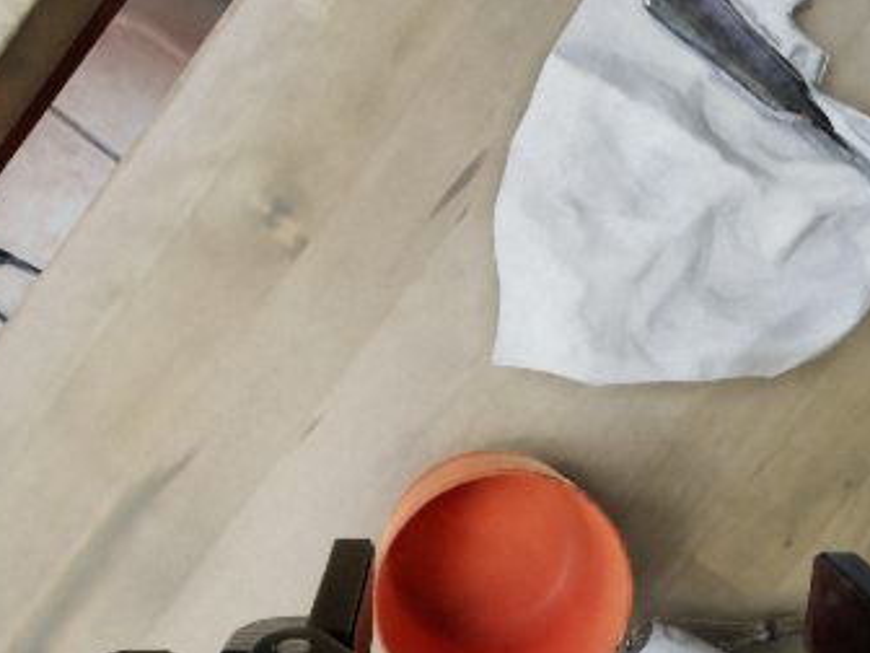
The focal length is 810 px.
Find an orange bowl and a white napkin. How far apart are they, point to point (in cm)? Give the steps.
Orange bowl: pixel (503, 628), depth ≈ 27.2 cm
White napkin: pixel (653, 206), depth ≈ 25.7 cm
Difference in the image plane ≈ 14.6 cm
Depth difference = 27.2 − 25.7 = 1.5 cm
Distance = √(difference in the image plane² + depth difference²) = √(14.6² + 1.5²) = 14.7 cm
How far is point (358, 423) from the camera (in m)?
0.264
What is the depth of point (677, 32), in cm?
24.9
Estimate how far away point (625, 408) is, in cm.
27.2
